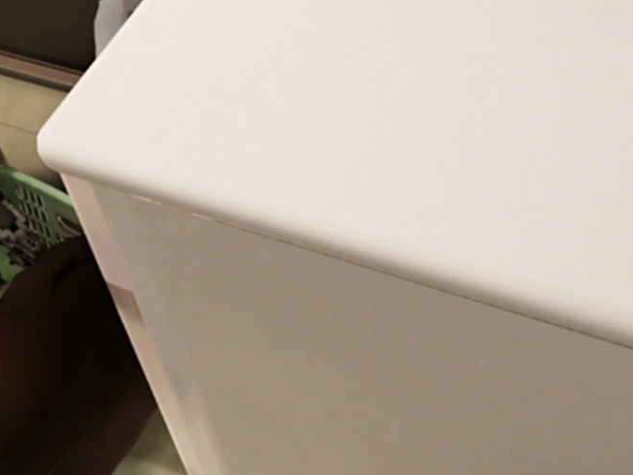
Operator: What is the range offset of the point at (68, 231) behind the point at (144, 47), in inches?
Robot: Approximately 29.7 in
Operator: From the camera, how far is the point at (567, 292), in inches?
Robot: Approximately 19.2 in
Operator: Is the point at (622, 36) nearer the camera than the point at (580, 370) is? Answer yes or no.
Robot: No
Operator: Could you estimate how far the point at (527, 442) is from the camera, in inches?
Robot: Approximately 24.3 in
Operator: What is the Euclidean distance between the point at (144, 47) and the point at (604, 430), in inches?
Robot: Approximately 15.4 in
Operator: From this vantage point, how far off is the point at (604, 430), in inches?
Robot: Approximately 22.3 in
Operator: Distance of the point at (68, 231) relative to the point at (567, 292), in inches?
Robot: Approximately 40.5 in
Operator: I'd like to know the distance between the point at (527, 442) and the point at (580, 370). Measure in inches.
Robot: Approximately 4.4 in
